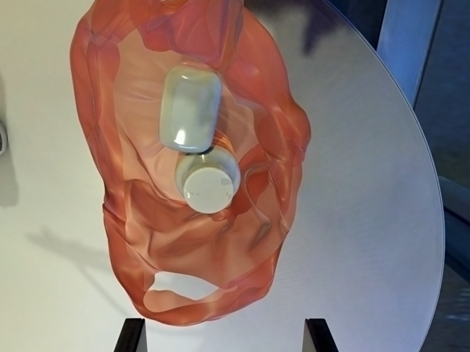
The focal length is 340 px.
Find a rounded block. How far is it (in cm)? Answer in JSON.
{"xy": [186, 112], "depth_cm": 23.9}
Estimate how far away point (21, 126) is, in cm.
33.6
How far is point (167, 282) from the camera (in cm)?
41.1
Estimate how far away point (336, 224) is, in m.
0.393
